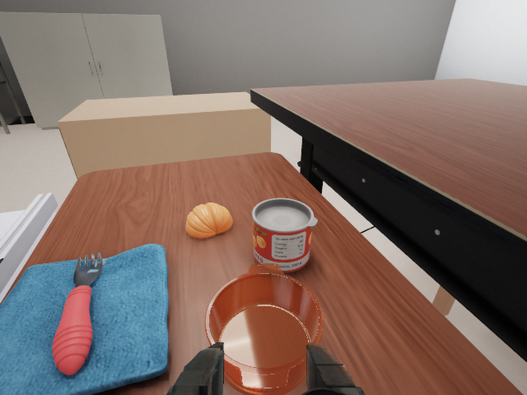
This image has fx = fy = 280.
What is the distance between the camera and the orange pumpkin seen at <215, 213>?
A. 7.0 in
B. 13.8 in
B
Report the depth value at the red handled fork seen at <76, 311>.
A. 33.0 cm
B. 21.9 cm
B
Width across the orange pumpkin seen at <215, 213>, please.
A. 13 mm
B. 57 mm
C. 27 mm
B
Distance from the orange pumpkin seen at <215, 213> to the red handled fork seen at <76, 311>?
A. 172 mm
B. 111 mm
A
